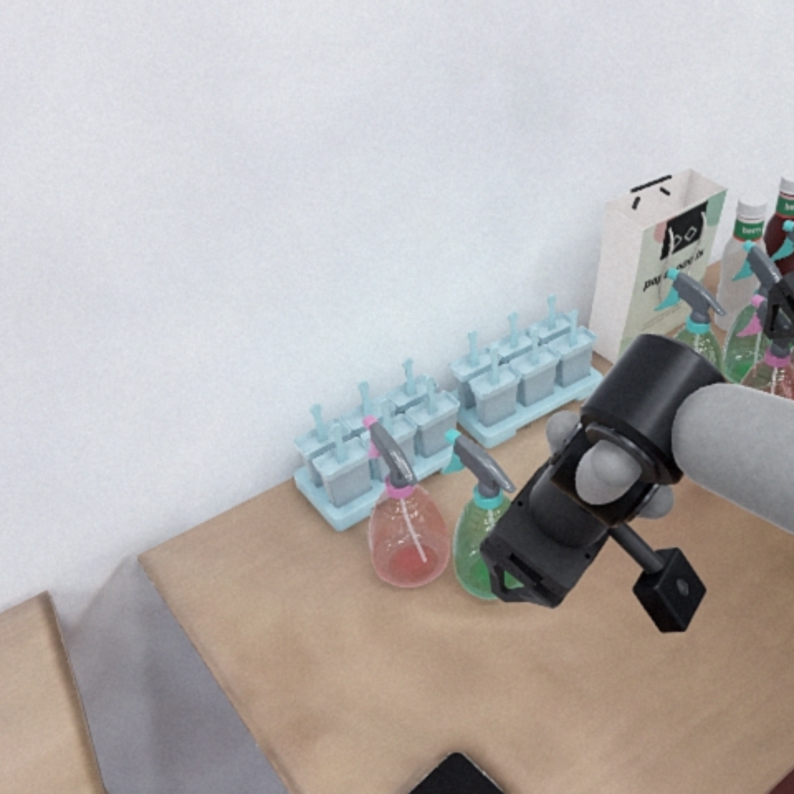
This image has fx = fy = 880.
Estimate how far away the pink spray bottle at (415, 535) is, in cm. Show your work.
Actual span: about 8.6 cm
Edge pixels: (368, 543), (448, 530)
Span in the image = sqrt((448 - 368)^2 + (543 - 530)^2) = 81 px
Depth = focal length * actual span / span in the image = 880 * 8.6 / 81 = 93.4 cm
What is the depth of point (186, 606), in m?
0.97
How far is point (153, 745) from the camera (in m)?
1.21
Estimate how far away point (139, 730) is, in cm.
118.3
